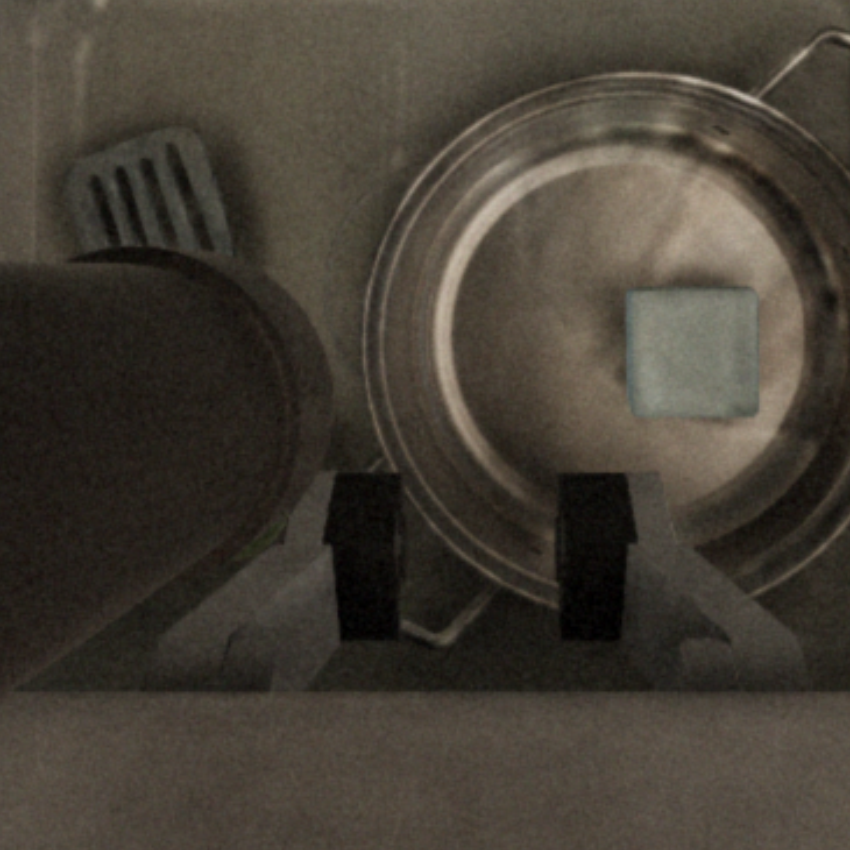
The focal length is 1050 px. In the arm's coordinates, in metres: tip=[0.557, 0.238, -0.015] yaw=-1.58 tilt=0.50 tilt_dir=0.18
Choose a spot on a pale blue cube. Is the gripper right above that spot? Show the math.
Pale blue cube: pixel (716, 350)
Spot straight below the gripper: (515, 433)
Offset right in the image ≈ 0.039 m
Offset up in the image ≈ 0.019 m
Image right, in the arm's axes = (cos(yaw), sin(yaw)) = (cos(-1.58), sin(-1.58)) = (-0.009, -1.000)
Image up, in the arm's axes = (-sin(yaw), cos(yaw)) = (1.000, -0.009)
Move = offset right × image right + offset up × image up = 0.039 × (-0.009, -1.000) + 0.019 × (1.000, -0.009) = (0.019, -0.039) m
Goal = tip + move = (0.557, 0.238) + (0.019, -0.039) = (0.576, 0.199) m
Length of the move = √(0.019² + (-0.039)²) = 0.043 m
Lined up (within 0.02 m)? 0.043 ≥ 0.02, so no
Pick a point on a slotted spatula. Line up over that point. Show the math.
Slotted spatula: pixel (203, 185)
Spot straight below the gripper: (515, 433)
Offset right in the image ≈ -0.066 m
Offset up in the image ≈ 0.052 m
Image right, in the arm's axes = (cos(yaw), sin(yaw)) = (cos(-1.58), sin(-1.58)) = (-0.009, -1.000)
Image up, in the arm's axes = (-sin(yaw), cos(yaw)) = (1.000, -0.009)
Move = offset right × image right + offset up × image up = -0.066 × (-0.009, -1.000) + 0.052 × (1.000, -0.009) = (0.053, 0.066) m
Goal = tip + move = (0.557, 0.238) + (0.053, 0.066) = (0.610, 0.304) m
Length of the move = √(0.053² + 0.066²) = 0.085 m
Already lined up (within 0.02 m)? 0.085 ≥ 0.02, so no
